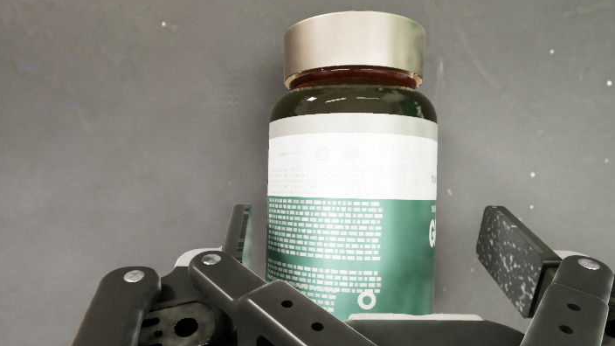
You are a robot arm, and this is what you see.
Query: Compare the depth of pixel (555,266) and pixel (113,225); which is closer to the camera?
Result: pixel (555,266)
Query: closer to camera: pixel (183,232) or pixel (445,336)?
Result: pixel (445,336)
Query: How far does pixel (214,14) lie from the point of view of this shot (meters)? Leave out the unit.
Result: 0.198
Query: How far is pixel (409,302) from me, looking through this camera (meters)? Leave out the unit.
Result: 0.138
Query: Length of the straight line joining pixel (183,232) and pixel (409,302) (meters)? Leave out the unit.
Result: 0.106
